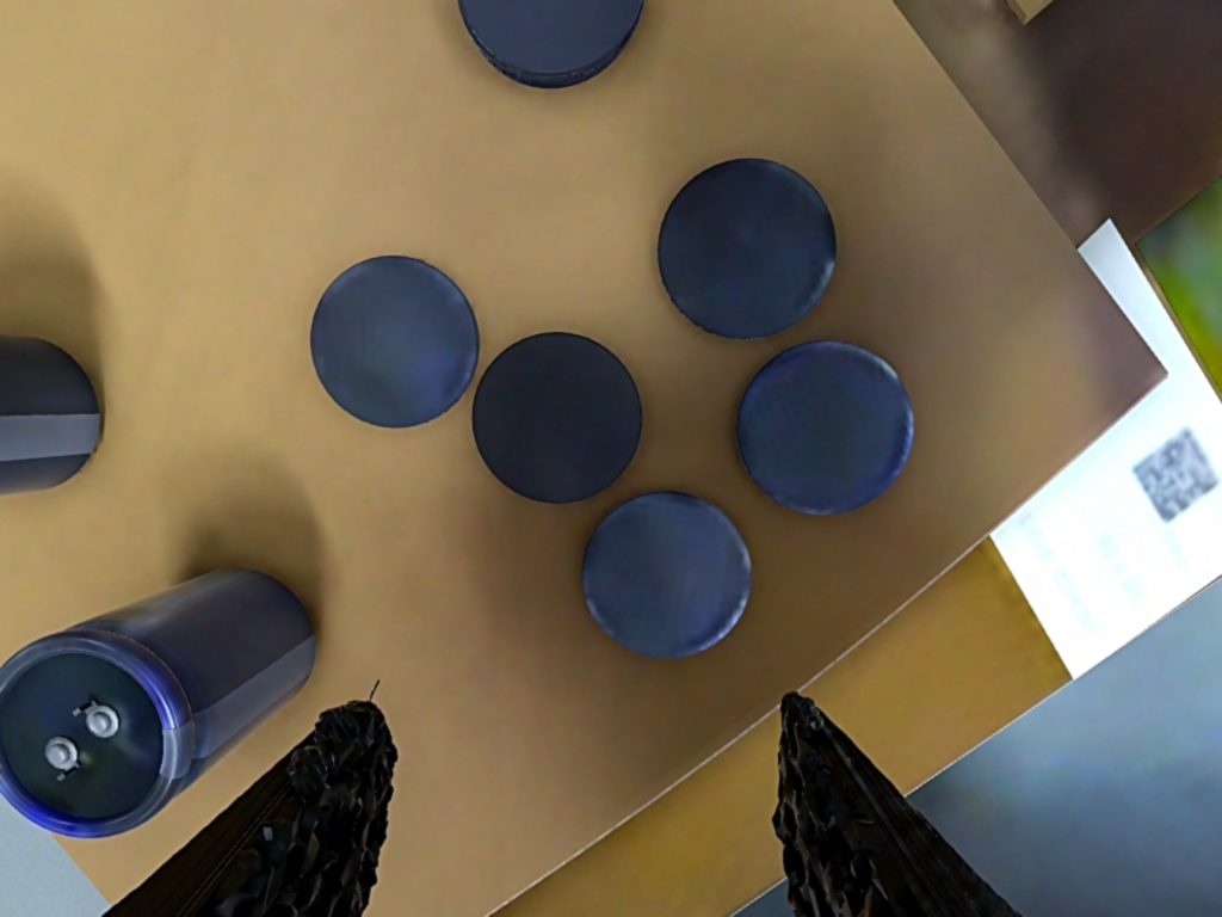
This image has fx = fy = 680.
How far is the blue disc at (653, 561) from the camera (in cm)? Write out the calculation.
Real span ≈ 4.0 cm
Endpoints: (606, 514), (725, 633)
Span in pixels = √((725 - 606)² + (633 - 514)²) = 168 px
Depth = focal length × real span / span in pixels = 680 × 4.0 / 168 = 16.2 cm
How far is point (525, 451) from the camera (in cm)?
16.1
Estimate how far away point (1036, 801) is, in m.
0.583
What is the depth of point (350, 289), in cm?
16.0
